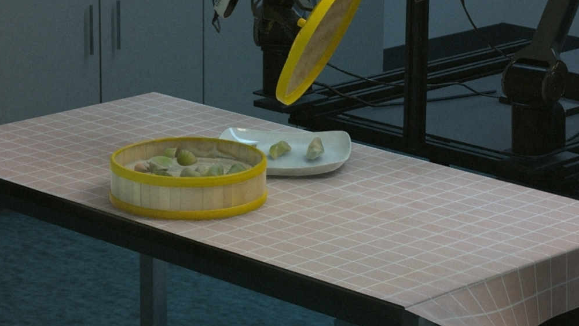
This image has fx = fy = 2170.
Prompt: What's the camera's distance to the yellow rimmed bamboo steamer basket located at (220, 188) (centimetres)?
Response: Roughly 344 cm from the viewpoint.

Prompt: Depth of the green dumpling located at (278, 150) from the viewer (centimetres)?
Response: The camera is 377 cm from the green dumpling located at (278, 150).

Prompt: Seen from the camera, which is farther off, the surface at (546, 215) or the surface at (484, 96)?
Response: It would be the surface at (484, 96).

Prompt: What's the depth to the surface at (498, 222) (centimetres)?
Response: I'd estimate 345 cm.

